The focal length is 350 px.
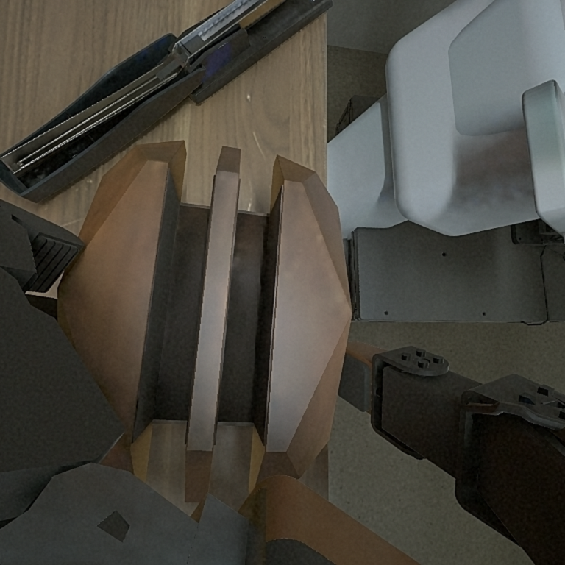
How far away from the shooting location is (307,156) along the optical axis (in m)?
0.281

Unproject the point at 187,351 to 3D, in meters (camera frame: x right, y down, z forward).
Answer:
(-0.049, 0.035, 0.180)

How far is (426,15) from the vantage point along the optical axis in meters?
1.191

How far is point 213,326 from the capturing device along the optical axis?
0.143 meters

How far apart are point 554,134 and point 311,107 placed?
0.234 metres

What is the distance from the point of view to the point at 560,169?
32.3 cm

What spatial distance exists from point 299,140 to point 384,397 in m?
0.213

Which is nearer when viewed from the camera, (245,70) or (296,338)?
(296,338)

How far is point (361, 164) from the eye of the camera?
2.176 ft

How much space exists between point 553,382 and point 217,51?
152.4 cm

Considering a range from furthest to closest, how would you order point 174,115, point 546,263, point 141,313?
point 546,263 → point 174,115 → point 141,313

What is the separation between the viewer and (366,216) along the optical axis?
720 millimetres

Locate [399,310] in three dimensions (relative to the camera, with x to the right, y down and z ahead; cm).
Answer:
(25.9, 6.2, 77.6)

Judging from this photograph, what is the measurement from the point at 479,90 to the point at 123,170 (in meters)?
0.486

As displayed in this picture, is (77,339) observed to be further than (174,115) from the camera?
No

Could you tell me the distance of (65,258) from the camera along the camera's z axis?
0.128 metres

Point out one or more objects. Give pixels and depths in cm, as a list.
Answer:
- black stapler (198, 73): 24.3 cm

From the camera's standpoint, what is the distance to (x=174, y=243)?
0.186m
